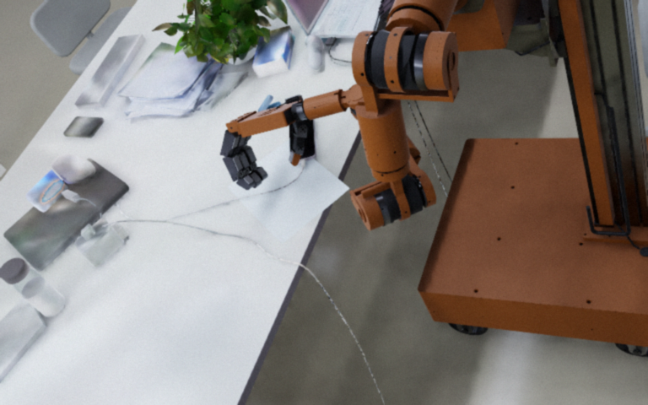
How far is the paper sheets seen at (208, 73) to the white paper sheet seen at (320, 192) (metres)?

0.72 metres

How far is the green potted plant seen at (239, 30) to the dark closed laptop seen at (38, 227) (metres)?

0.80 metres

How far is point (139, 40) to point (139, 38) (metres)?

0.01 metres

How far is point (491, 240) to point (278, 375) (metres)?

0.85 metres

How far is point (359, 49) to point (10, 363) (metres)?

1.20 metres

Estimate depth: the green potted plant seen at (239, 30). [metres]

2.15 metres

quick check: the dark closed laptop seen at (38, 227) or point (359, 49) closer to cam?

Point (359, 49)

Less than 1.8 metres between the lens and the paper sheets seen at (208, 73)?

No

